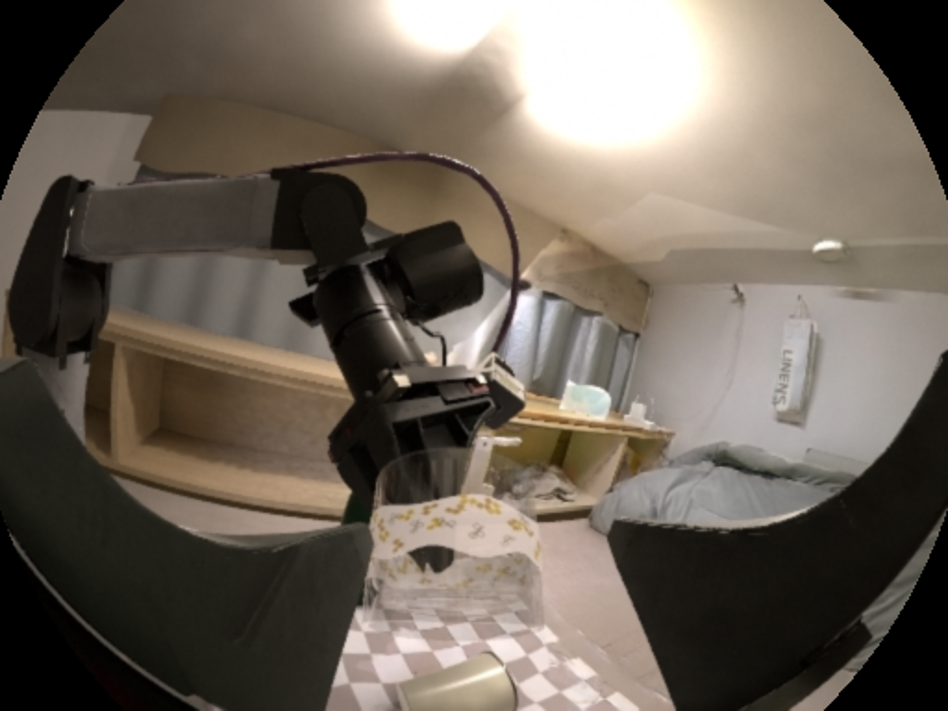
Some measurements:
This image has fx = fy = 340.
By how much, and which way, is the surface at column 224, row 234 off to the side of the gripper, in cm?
left: 17.1 cm
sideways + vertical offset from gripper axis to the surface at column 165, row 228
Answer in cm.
left: 21.7 cm, up: 11.7 cm
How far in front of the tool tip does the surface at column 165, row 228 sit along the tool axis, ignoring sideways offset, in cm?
9.7 cm
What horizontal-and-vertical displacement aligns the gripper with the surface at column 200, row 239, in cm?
left: 19.0 cm, up: 10.3 cm
